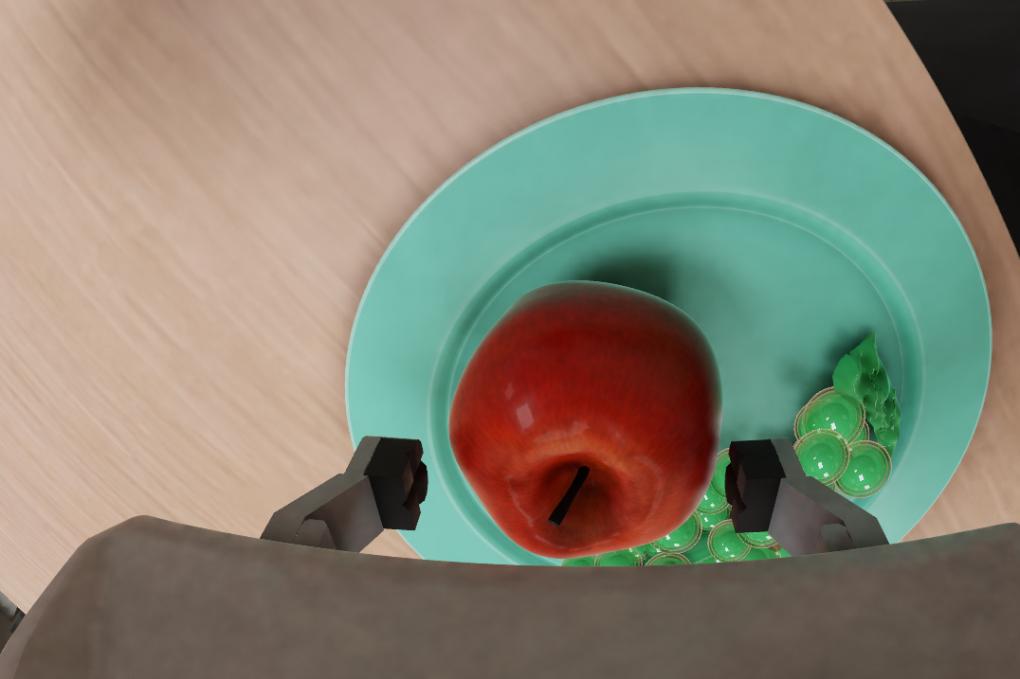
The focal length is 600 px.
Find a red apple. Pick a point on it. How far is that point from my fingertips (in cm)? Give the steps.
Where the fingertips would meet: pixel (575, 460), depth ≈ 14.7 cm
Red apple: pixel (535, 409), depth ≈ 11.9 cm
Ahead = object depth - fingertip depth = 11.9 - 14.7 = -2.8 cm
Right of the fingertips ≈ -0.7 cm
Down from the fingertips ≈ -1.9 cm
Total distance = √(ahead² + right² + down²) = √((-2.8)² + (-0.7)² + (-1.9)²) = 3.5 cm
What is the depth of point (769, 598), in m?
0.09
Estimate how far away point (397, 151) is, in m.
0.17
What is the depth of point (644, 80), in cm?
16.6
